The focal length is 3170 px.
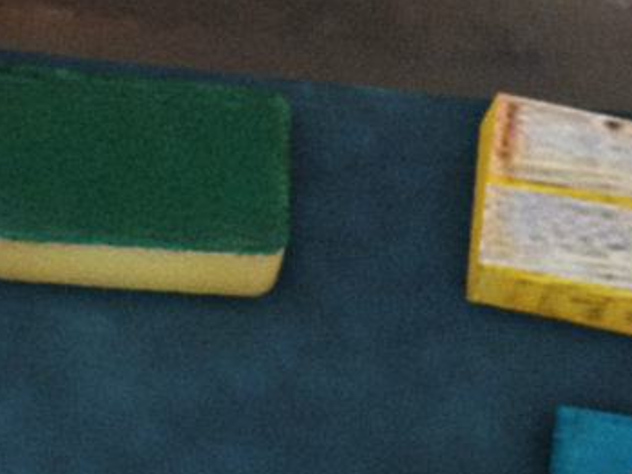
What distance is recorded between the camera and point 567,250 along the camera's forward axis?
1073 mm

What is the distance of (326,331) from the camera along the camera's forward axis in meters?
1.06

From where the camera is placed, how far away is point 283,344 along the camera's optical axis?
1057 millimetres

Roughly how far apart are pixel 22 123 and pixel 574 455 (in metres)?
0.21

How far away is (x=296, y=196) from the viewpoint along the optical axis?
1088 mm

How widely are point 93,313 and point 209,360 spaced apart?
4.1cm

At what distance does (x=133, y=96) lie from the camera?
3.481 feet

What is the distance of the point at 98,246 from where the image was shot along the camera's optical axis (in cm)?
103.3

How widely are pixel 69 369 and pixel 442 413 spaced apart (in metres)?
0.12

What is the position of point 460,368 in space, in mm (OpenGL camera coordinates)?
(49, -44, -1066)

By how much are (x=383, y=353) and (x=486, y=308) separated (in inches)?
1.66

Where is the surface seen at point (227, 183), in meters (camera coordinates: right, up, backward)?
(-0.029, 0.018, -1.051)

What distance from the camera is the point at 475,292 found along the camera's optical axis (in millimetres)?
1075

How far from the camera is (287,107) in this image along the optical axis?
1.07 m

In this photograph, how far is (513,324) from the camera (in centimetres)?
107.9

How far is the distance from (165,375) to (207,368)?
1.4 centimetres

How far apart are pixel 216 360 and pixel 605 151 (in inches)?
6.23

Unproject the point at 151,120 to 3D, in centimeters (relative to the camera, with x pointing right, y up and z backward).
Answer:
(-5.5, 3.9, -105.8)
